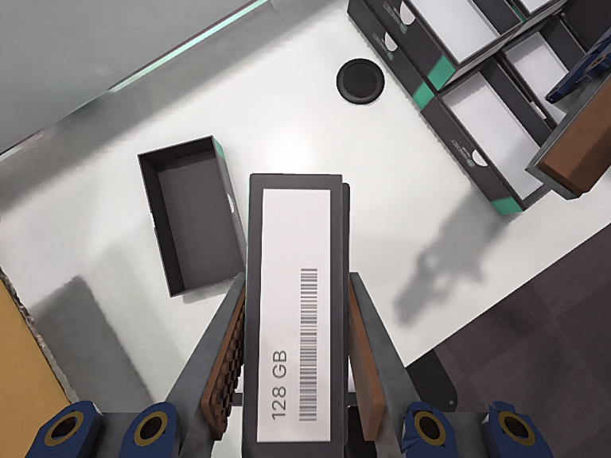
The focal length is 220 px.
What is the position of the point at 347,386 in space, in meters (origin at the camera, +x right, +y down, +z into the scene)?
(0.016, 0.060, 0.086)

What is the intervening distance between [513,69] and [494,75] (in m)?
0.020

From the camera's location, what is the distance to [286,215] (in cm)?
8.7

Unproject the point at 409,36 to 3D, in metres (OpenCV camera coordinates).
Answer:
(0.137, -0.253, 0.296)

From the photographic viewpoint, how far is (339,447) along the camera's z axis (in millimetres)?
81

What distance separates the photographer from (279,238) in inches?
3.41

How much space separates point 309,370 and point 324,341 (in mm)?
12

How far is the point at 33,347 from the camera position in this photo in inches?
8.45

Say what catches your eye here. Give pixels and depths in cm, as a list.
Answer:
- open box (485,133): 33.5 cm
- dark box (289,247): 8.6 cm
- black disc (358,74): 35.0 cm

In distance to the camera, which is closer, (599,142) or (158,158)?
(599,142)

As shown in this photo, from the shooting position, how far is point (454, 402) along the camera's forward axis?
67.1 centimetres

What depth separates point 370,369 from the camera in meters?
0.065

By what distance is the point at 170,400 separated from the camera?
57 millimetres

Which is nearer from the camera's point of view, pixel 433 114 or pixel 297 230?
pixel 297 230

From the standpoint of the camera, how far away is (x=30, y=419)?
202 mm

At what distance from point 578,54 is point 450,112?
0.211 meters

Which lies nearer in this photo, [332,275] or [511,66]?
[332,275]

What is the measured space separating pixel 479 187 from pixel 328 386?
38.3 centimetres
